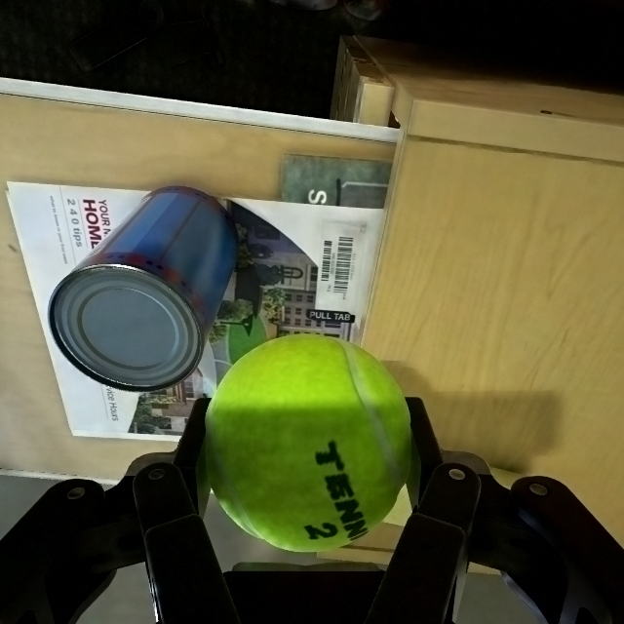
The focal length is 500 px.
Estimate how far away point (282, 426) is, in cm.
13.0
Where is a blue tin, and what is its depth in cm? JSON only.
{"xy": [181, 257], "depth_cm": 24.5}
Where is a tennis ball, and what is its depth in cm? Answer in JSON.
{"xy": [302, 418], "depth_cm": 13.0}
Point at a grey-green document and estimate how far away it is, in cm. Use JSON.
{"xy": [307, 172], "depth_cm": 30.9}
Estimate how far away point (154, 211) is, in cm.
27.5
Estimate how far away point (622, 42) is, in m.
0.881
